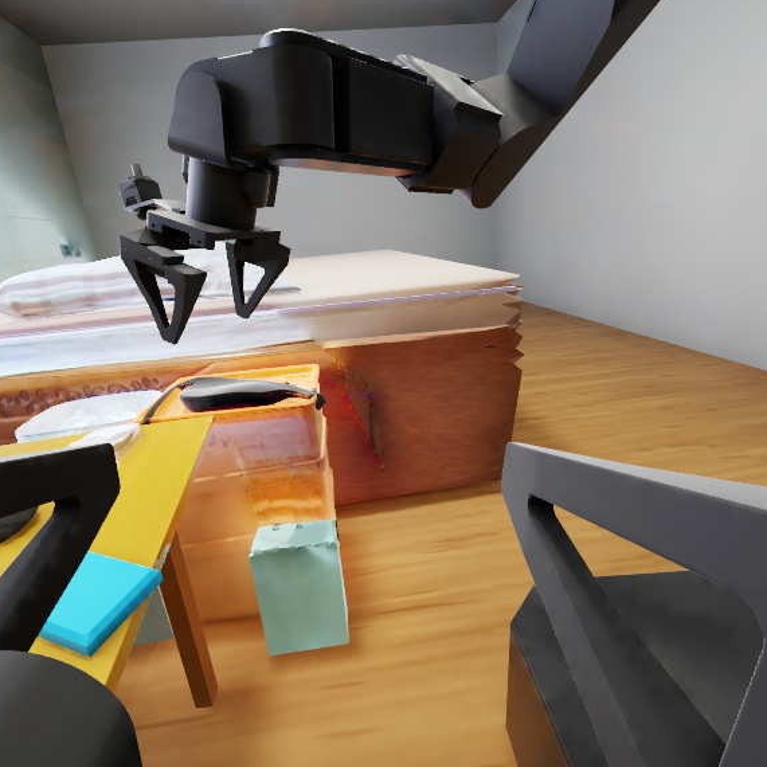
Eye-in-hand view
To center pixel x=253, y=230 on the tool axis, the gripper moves 75 mm left and 69 mm up.
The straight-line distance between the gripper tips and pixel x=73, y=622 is 302 mm.
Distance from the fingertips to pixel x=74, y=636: 296 mm.
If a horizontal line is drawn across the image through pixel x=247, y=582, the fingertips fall above it.
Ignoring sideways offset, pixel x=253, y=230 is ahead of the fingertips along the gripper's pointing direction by 268 mm.
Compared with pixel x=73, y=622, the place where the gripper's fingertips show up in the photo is higher.
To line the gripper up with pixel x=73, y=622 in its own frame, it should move 187 mm left and 201 mm down.
